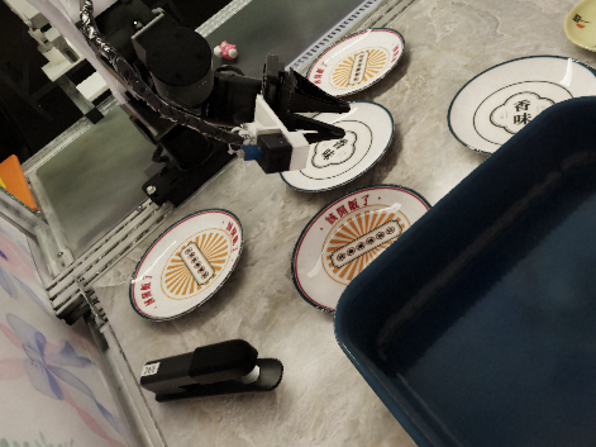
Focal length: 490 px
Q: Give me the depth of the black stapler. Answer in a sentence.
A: The depth is 47.9 cm.
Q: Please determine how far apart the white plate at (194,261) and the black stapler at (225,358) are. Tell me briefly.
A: About 23.4 cm, straight-line.
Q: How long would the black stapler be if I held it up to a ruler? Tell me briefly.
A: Best guess, 15.1 cm.
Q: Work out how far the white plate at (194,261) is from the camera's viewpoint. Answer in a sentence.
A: That's 67.7 cm.
